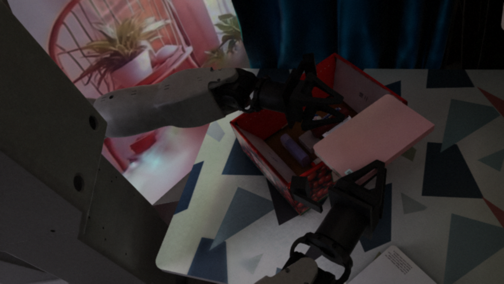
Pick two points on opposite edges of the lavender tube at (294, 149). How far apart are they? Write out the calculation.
Actual size ≈ 9.0 cm
Edge pixels: (281, 135), (308, 164)
Size in pixels = √((308 - 281)² + (164 - 135)²) = 40 px
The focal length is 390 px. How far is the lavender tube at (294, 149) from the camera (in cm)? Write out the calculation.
Depth = focal length × actual size / size in pixels = 390 × 9.0 / 40 = 87.8 cm
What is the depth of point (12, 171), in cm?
49.6
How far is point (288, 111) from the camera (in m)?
0.718
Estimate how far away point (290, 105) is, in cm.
70.4
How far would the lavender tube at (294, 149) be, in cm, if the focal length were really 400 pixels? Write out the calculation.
Depth = focal length × actual size / size in pixels = 400 × 9.0 / 40 = 90.0 cm
